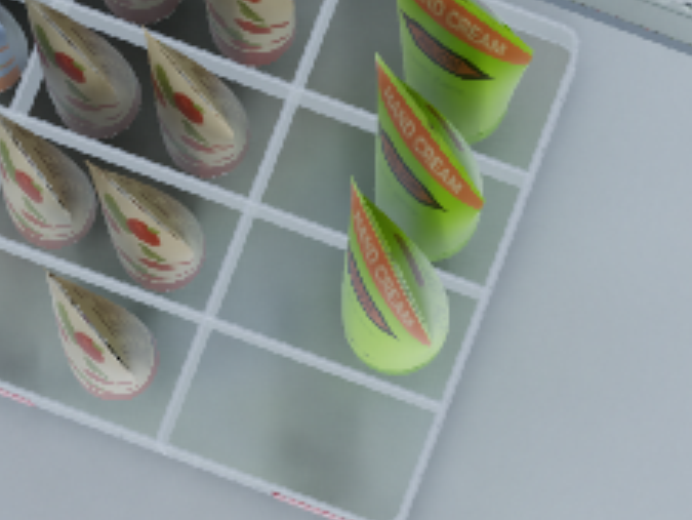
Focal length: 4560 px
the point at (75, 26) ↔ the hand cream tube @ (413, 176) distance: 10 centimetres.
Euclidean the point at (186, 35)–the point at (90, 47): 10 centimetres.
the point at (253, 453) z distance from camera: 127 centimetres.
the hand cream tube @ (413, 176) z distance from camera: 115 centimetres.
